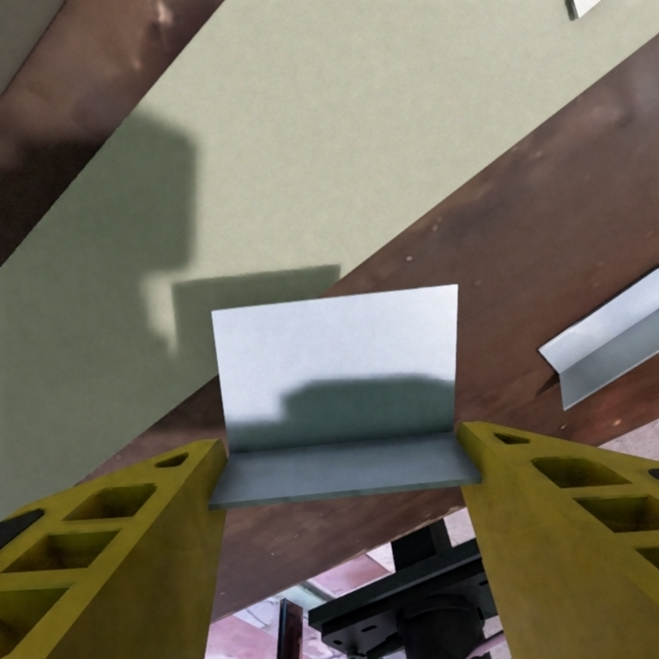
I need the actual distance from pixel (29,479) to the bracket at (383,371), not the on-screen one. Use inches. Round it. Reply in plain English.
Just about 7 inches.
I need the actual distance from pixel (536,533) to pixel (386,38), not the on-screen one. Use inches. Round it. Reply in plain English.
Just about 5 inches.
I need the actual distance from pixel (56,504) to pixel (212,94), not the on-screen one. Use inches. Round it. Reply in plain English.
Just about 4 inches.
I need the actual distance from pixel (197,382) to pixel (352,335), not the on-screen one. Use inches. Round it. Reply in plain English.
Just about 3 inches.
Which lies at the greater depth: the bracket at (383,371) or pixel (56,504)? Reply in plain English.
The bracket at (383,371) sits farther back.
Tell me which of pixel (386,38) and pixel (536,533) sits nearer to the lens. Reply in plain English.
Pixel (536,533) is closer to the camera.
